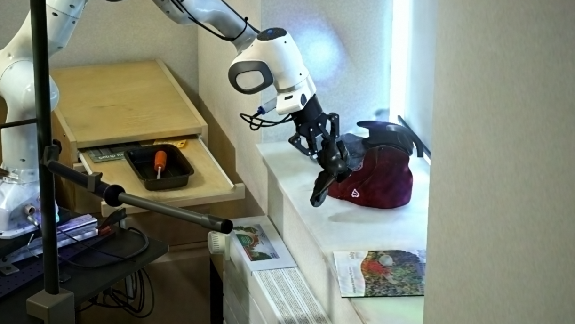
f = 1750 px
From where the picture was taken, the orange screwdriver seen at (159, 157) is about 4.74 m away.
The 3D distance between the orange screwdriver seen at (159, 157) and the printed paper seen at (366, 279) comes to 0.94 m.
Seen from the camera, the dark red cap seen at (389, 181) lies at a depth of 4.36 m.
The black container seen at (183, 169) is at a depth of 4.70 m.
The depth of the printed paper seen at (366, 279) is 4.01 m.
